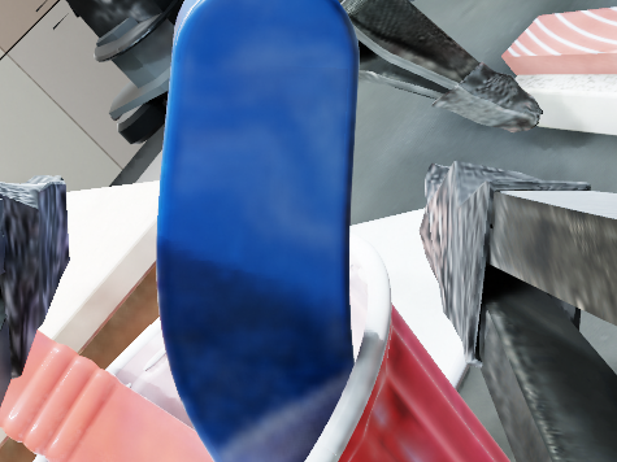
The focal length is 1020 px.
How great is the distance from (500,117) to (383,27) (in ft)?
0.18

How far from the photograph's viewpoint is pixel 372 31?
13.99 inches

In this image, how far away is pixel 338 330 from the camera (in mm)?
148

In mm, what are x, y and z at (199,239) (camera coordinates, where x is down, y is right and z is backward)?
(1, -15, -139)

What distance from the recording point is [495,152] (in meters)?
0.43

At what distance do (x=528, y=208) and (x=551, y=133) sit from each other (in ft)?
1.01

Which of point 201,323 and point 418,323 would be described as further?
point 418,323

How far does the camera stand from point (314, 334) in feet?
0.49

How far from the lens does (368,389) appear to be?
149 mm

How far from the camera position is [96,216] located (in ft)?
1.04

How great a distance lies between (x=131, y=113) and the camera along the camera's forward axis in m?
0.96

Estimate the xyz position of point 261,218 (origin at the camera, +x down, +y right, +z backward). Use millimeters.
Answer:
(-2, -6, -138)

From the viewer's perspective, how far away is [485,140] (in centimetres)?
44.4

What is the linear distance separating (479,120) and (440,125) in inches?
4.32

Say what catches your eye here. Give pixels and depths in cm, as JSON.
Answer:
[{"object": "blue handled utensil", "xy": [289, 148], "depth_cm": 13.4}, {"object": "toy salmon slice", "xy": [551, 47], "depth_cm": 38.2}]

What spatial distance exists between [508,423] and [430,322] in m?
0.24
